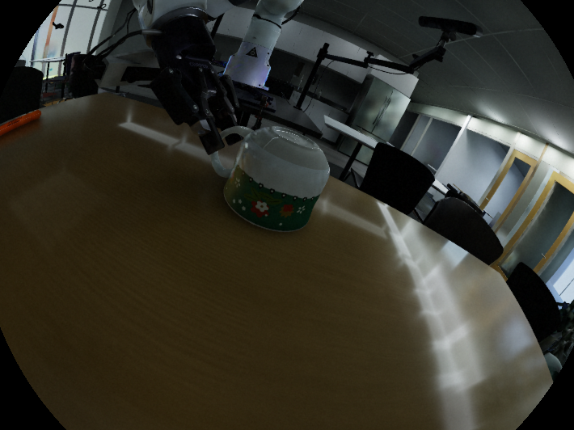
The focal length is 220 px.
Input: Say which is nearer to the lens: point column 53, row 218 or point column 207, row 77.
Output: Point column 53, row 218
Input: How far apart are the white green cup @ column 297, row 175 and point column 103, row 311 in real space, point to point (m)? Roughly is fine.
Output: 0.20 metres
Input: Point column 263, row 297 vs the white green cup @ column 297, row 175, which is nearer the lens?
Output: Point column 263, row 297
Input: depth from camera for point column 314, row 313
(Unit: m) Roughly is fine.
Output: 0.17 metres
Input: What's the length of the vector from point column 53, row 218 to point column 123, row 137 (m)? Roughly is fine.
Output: 0.20 metres
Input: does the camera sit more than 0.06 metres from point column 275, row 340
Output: Yes
